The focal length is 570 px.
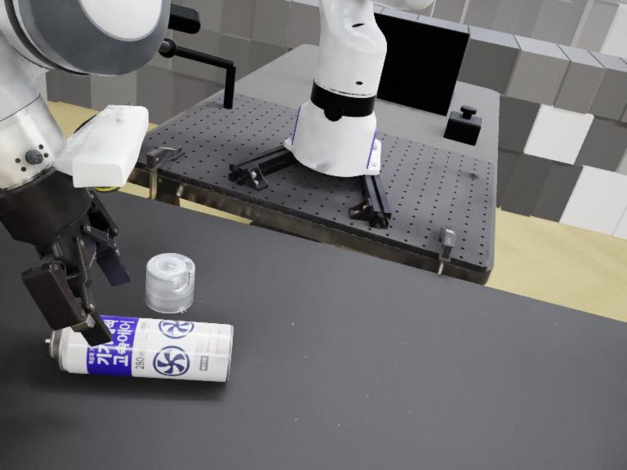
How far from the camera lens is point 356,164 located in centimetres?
99.2

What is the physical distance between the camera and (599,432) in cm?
64.3

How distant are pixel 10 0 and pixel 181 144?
672 mm

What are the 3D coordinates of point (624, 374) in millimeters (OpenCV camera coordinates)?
(404, 182, 738)

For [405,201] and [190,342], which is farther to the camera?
[405,201]

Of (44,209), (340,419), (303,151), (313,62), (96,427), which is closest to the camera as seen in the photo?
(44,209)

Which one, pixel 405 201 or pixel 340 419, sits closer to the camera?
pixel 340 419

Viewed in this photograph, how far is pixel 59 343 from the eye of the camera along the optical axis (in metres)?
0.56

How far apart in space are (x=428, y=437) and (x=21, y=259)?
0.55 m

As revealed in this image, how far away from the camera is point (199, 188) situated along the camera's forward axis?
96.1cm

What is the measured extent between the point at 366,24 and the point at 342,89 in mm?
107

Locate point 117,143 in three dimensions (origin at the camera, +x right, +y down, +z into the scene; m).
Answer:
(-0.159, -0.075, 0.461)

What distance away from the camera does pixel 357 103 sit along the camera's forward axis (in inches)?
36.80

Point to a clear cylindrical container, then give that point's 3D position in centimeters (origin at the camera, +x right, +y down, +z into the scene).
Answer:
(176, 292), at (-16.4, 6.9, 68.3)

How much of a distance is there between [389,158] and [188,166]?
426 mm

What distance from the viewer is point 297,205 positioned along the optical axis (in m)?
0.94

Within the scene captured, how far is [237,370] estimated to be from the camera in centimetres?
63.3

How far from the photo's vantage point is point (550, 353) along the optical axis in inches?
29.54
